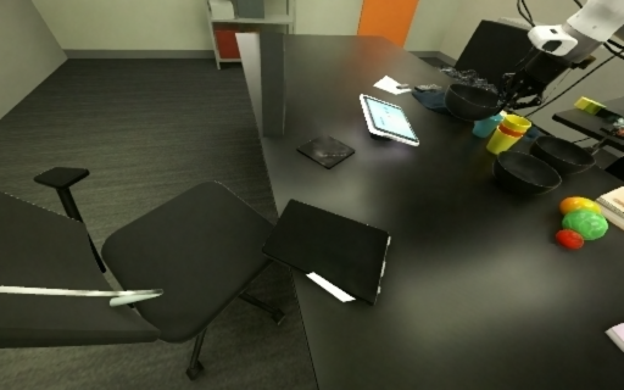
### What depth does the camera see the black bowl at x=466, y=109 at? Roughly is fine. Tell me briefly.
Roughly 0.68 meters.

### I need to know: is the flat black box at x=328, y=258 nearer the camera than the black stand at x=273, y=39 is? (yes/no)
Yes

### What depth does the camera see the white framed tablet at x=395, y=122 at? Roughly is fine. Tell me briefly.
0.83 meters, roughly.

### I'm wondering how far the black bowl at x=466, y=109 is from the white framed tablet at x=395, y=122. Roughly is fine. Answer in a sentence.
My estimate is 0.22 meters.

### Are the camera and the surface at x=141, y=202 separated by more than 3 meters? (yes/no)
No

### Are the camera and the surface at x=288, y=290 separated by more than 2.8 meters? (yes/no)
No

